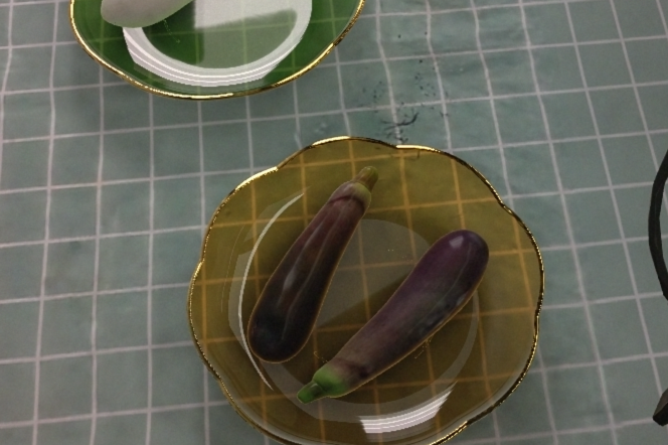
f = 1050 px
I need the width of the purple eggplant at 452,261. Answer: 3.7cm
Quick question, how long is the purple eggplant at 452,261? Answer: 14.9cm
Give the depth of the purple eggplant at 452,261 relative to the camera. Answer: 72.2cm
